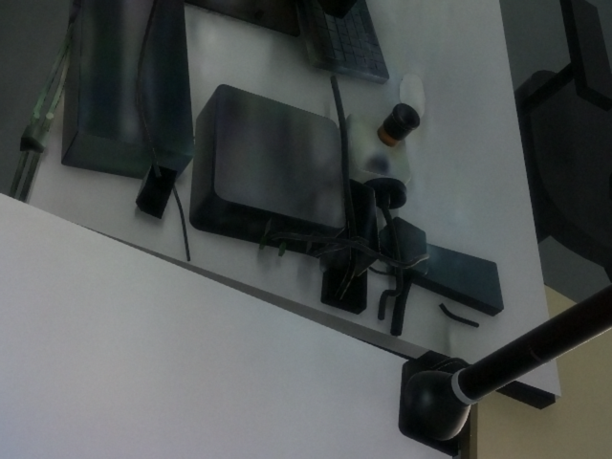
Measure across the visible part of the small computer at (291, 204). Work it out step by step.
Physical size ~ 23.8 cm
Edges: (228, 85), (341, 299)
Size in pixels = sqrt((341 - 228)**2 + (299 - 85)**2) = 242 px
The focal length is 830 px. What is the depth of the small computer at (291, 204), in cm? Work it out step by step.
Distance from the camera = focal length * physical size / size in pixels = 830 * 23.8 / 242 = 81.6 cm
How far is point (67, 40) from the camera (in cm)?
79.4
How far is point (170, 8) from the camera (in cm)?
84.4
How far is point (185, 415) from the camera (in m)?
0.64
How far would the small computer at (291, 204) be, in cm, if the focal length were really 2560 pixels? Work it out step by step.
Distance from the camera = focal length * physical size / size in pixels = 2560 * 23.8 / 242 = 251.8 cm
